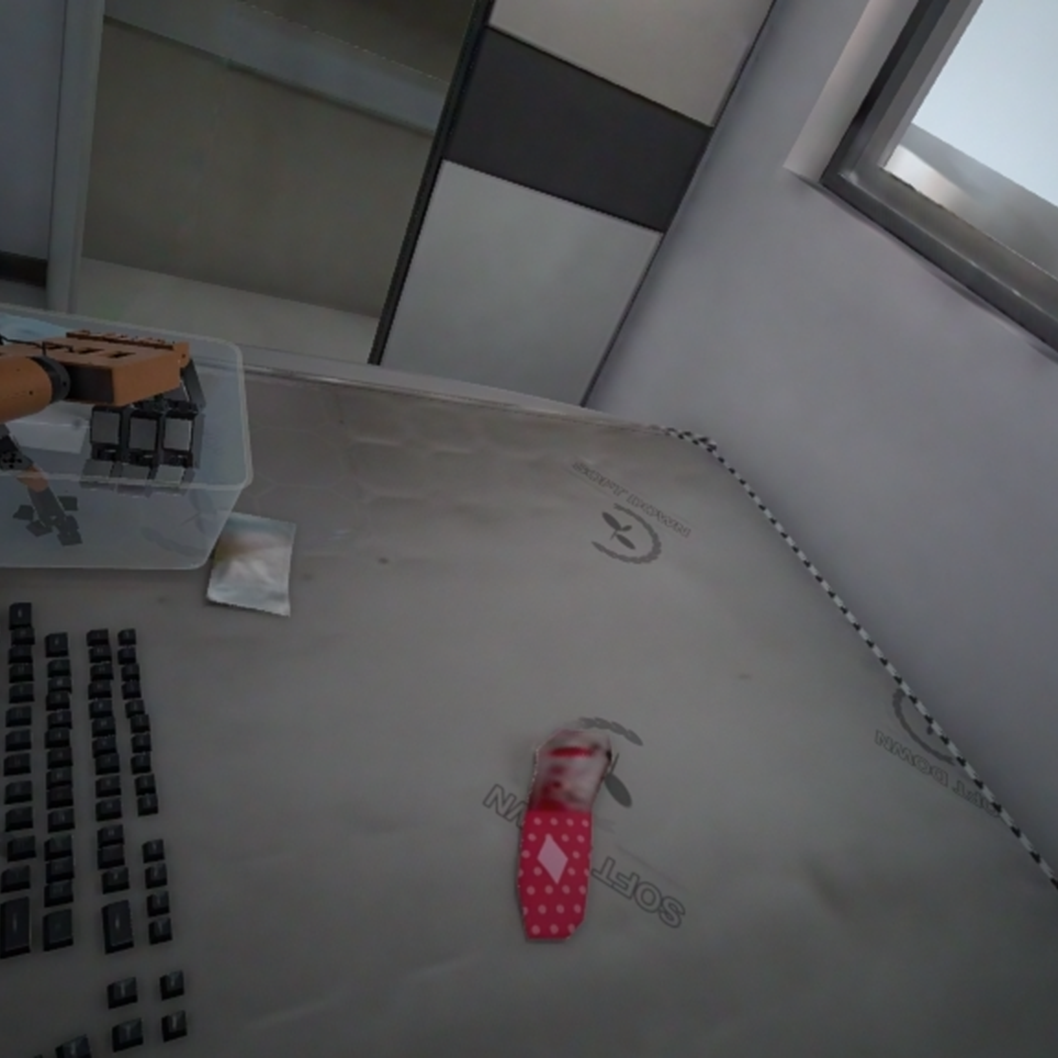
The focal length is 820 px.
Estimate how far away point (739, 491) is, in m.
1.632
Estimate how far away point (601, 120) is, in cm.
169.2
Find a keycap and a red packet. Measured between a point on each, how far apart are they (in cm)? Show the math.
Keycap: at (8, 928), depth ≈ 57.7 cm
Red packet: at (561, 781), depth ≈ 88.0 cm
Gap across the image ≈ 35.8 cm
Depth gap = 88.0 - 57.7 = 30.3 cm
Distance = √(gap across the image² + depth gap²) = √(35.8² + 30.3²) = 46.9 cm
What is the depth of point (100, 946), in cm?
59.8
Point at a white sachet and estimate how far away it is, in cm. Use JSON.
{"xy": [237, 562], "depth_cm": 92.0}
